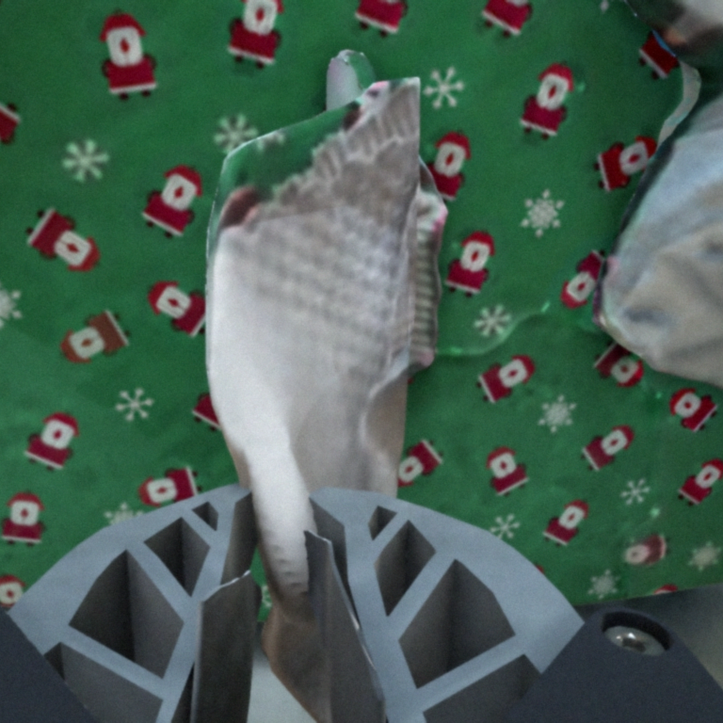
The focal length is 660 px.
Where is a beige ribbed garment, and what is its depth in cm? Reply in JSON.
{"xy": [304, 228], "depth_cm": 14.6}
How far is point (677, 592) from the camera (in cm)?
34.3
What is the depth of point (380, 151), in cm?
15.9
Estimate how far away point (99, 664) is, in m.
0.064
